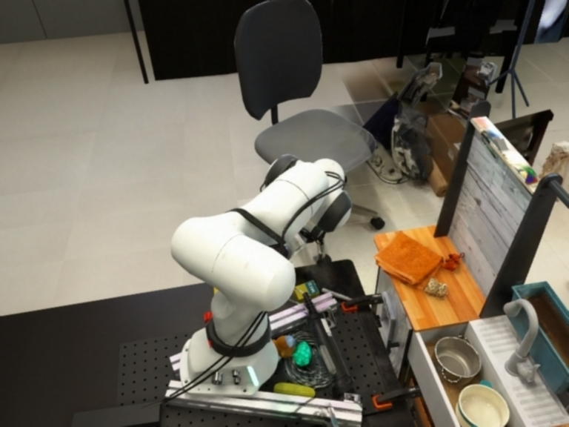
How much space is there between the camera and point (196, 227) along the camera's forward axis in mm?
892

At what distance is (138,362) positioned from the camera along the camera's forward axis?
118.9cm

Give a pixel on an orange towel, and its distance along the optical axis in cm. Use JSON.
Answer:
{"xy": [415, 267], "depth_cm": 154.5}

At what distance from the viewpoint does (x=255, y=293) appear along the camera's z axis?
0.818 m

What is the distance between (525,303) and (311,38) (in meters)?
1.545

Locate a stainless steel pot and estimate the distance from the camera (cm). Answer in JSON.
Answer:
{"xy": [450, 351], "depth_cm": 145.4}

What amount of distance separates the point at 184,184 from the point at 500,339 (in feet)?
6.535

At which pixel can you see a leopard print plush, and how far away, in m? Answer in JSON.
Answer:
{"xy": [437, 290], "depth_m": 1.474}

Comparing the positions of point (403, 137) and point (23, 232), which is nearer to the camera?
point (23, 232)

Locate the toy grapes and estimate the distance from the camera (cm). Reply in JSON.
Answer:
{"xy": [303, 352], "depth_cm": 113.5}

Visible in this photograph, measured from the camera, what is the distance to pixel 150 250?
2.490 metres

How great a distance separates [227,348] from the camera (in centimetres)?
99.0

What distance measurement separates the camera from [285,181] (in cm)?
98.1

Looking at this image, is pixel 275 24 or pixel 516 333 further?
pixel 275 24

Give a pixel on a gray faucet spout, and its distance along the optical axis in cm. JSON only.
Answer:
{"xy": [511, 310], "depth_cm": 126.3}

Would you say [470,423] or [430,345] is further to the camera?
[430,345]

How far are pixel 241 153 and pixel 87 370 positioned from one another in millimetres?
2056

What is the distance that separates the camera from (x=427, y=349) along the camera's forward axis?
1459 mm

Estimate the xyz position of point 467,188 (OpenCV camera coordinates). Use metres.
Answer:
(0.562, -0.076, 1.501)

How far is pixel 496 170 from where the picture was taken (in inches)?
51.62

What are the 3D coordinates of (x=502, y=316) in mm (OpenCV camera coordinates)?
(638, 302, 1428)

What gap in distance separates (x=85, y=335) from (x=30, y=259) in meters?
1.433
